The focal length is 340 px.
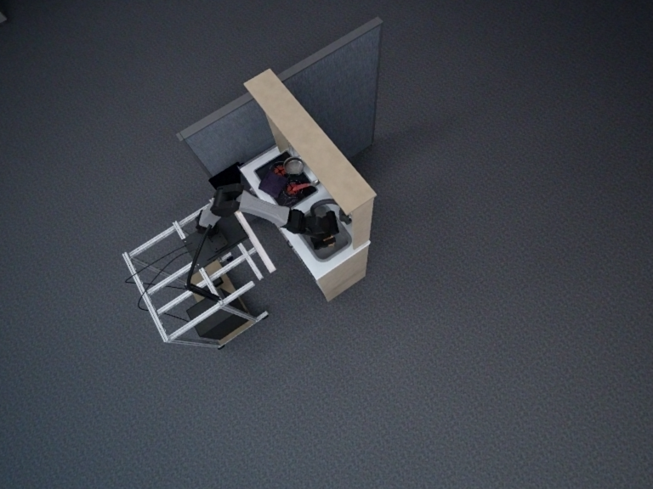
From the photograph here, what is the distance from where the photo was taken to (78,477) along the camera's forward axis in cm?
180.1

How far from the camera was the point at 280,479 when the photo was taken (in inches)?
67.81

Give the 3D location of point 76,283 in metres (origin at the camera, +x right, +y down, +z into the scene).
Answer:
(-1.618, 0.255, 2.173)

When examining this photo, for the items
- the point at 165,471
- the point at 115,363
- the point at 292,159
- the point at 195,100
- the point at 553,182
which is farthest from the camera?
the point at 195,100

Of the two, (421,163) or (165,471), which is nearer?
(165,471)

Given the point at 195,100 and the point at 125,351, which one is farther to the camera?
the point at 195,100

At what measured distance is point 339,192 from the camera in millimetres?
1035

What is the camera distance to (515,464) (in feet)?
5.45

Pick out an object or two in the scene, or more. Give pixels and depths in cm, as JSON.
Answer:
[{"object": "purple towel", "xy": [274, 182], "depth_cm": 154.5}]

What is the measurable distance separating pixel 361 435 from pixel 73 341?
179.7 cm

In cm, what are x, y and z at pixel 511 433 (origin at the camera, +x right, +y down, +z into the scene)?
(93.8, 96.0, 170.6)

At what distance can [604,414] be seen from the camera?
66.91 inches

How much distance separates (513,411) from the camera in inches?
68.38

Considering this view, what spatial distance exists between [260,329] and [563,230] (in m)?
1.91

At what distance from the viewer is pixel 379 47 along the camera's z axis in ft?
5.31

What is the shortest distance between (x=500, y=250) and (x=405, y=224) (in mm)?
581

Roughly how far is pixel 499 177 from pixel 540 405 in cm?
134.4

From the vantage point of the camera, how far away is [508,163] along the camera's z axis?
220.4 cm
